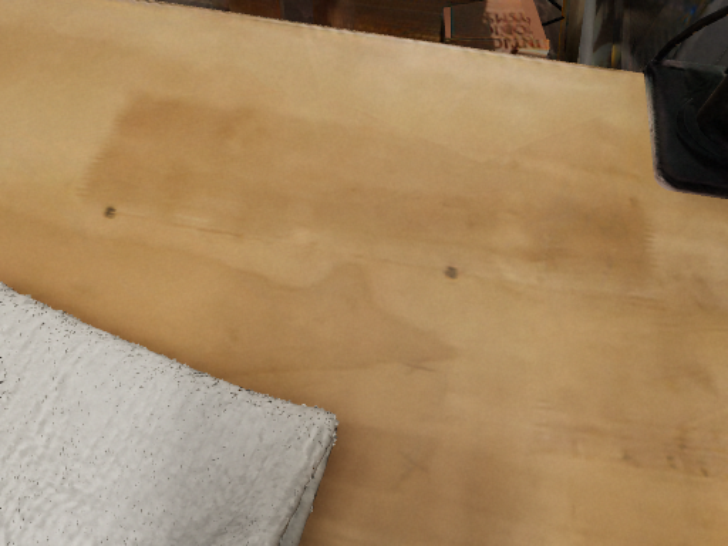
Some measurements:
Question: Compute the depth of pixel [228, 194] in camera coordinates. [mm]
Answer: 276 millimetres

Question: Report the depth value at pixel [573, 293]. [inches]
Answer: 10.1 inches

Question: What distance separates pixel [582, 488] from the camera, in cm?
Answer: 21.6 centimetres

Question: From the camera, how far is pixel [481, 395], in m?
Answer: 0.232 metres

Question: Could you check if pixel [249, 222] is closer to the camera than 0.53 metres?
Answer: yes

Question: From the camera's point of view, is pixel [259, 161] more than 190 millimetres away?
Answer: yes

